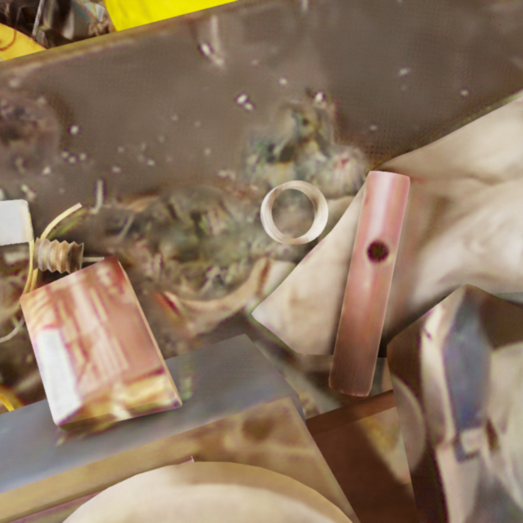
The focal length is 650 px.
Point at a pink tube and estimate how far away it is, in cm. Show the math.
Pixel: (379, 201)
Edges: (348, 394), (389, 172)
Span in pixels = sqrt((389 - 348)**2 + (394 - 172)**2) = 226 px
True span ~ 9.4 cm
Distance = focal length * true span / span in pixels = 650 * 9.4 / 226 = 27.0 cm
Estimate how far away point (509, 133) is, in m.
0.311
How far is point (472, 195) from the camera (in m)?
0.295
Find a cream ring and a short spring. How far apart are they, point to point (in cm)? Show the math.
Cream ring: pixel (267, 218), depth ~ 29.0 cm
Short spring: pixel (62, 255), depth ~ 27.6 cm
Gap in the image plane ~ 8.9 cm
Depth gap = 29.0 - 27.6 = 1.4 cm
Total distance = sqrt(gap in the image plane**2 + depth gap**2) = sqrt(8.9**2 + 1.4**2) = 9.0 cm
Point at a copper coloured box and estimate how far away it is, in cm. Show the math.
Pixel: (82, 378)
Edges: (41, 376), (150, 329)
Span in pixels = sqrt((150 - 41)**2 + (376 - 329)**2) = 119 px
True span ~ 4.4 cm
Distance = focal length * true span / span in pixels = 650 * 4.4 / 119 = 24.0 cm
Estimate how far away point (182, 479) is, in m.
0.077
